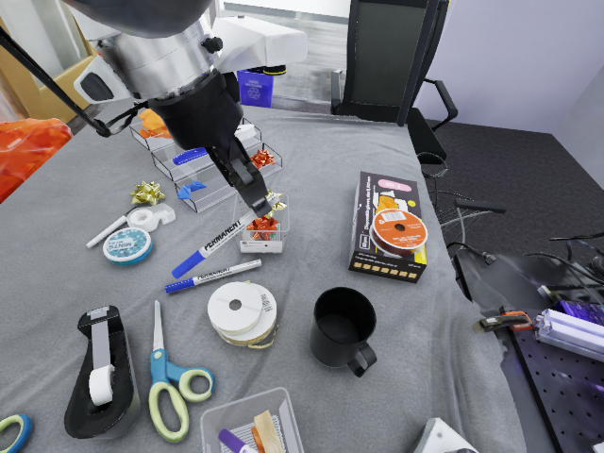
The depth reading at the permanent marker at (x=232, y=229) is 390 mm.
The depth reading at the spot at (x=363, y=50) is 1486 mm.
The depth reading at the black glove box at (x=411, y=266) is 551 mm.
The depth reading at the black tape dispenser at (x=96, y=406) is 375 mm.
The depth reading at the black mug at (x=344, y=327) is 472 mm.
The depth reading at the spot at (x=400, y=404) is 437 mm.
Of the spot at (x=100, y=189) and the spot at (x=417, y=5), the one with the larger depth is the spot at (x=417, y=5).
